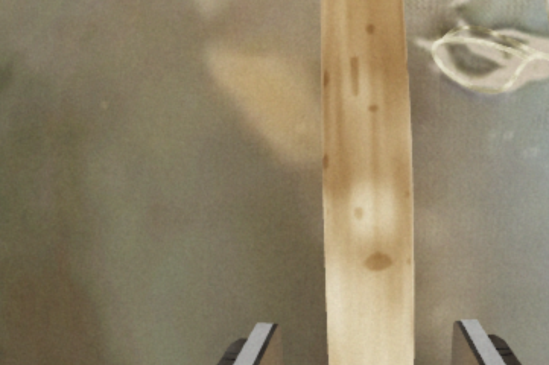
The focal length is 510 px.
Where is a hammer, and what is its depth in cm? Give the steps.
Position in the image: (364, 352)
Edges: (322, 177), (411, 174)
Size in the image = √((411 - 322)² + (177 - 174)²) = 89 px
True size ≈ 2.7 cm
Distance from the camera = focal length · true size / size in the image = 510 · 2.7 / 89 = 15.5 cm
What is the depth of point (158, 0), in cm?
16.4
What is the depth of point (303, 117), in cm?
16.6
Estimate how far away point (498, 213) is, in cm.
16.7
